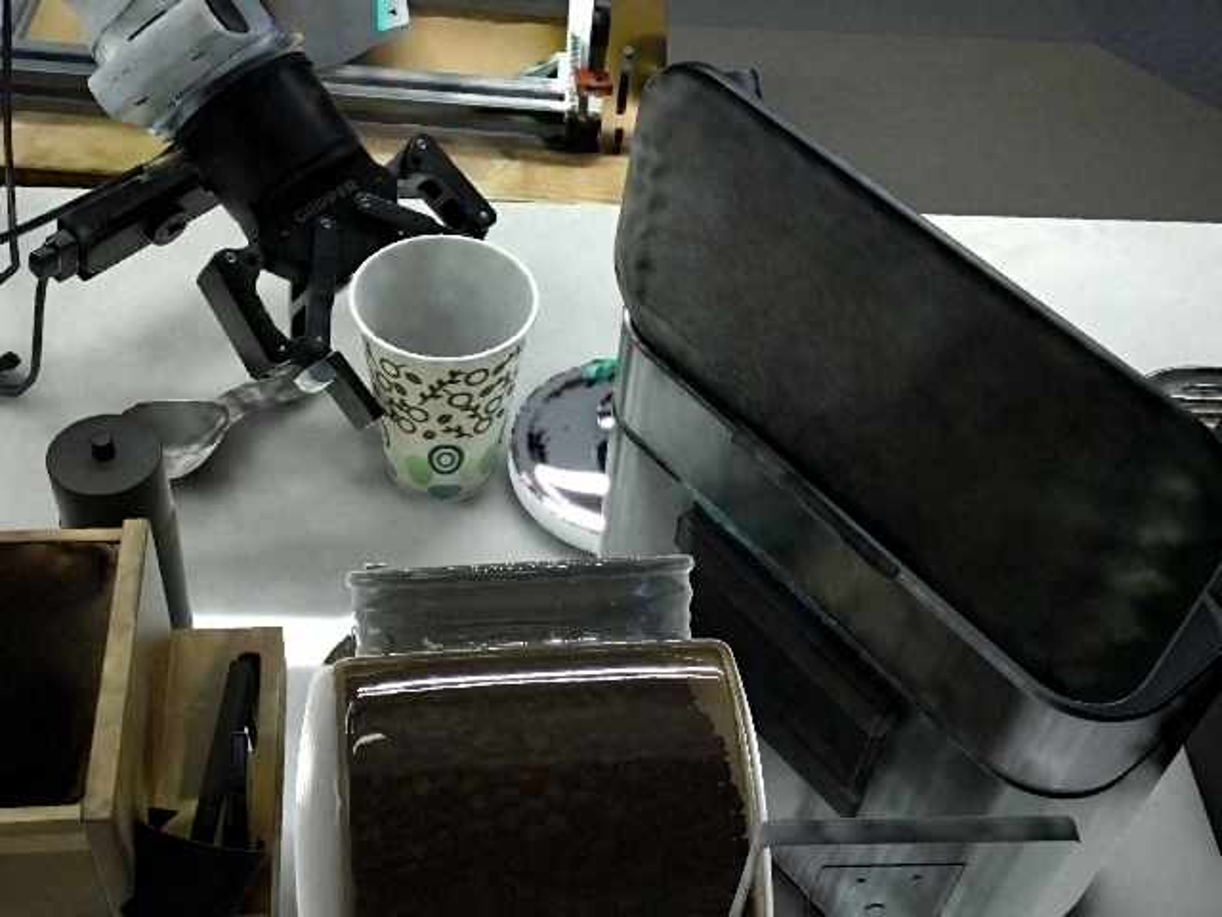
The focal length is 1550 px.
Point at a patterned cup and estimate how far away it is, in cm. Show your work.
Pixel: (426, 352)
Edge pixels: (427, 235), (489, 481)
Apparent size = sqrt((489 - 427)^2 + (481 - 235)^2) = 254 px
Physical size ≈ 12.8 cm
Distance from the camera = focal length * physical size / apparent size = 1550 * 12.8 / 254 = 78.1 cm
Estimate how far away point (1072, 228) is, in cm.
98.7
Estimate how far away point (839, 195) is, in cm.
46.2
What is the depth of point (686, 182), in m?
0.513
